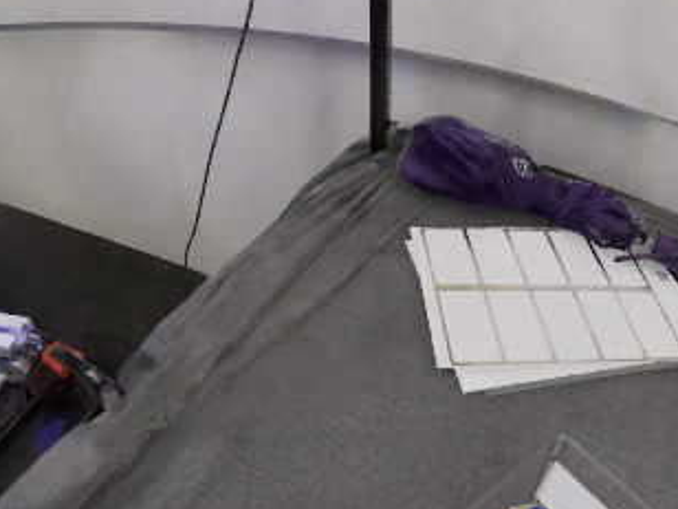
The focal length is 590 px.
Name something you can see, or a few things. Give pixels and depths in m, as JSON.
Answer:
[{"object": "purple umbrella", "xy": [458, 164], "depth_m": 0.688}, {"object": "white label sheets", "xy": [505, 307], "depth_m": 0.581}]

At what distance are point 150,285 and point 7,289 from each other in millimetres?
181

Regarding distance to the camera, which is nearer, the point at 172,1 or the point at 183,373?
the point at 183,373

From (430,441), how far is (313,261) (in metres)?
0.250

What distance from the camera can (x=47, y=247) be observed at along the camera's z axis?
672 mm

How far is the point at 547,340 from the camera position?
545 mm

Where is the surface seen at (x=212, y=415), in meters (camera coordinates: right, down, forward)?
(-0.107, 0.135, 0.481)

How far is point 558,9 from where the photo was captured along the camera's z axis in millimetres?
685

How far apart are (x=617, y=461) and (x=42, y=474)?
1.558 ft

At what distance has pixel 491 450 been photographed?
0.454 metres

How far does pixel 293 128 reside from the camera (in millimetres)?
1003

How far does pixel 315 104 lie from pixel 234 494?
68.4 centimetres

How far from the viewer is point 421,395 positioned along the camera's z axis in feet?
1.638

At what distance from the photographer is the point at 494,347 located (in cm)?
53.8

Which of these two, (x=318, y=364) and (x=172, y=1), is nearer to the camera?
(x=318, y=364)

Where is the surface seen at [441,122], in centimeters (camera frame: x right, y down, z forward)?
(12.4, -16.2, 70.8)

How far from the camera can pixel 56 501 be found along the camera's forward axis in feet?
1.266
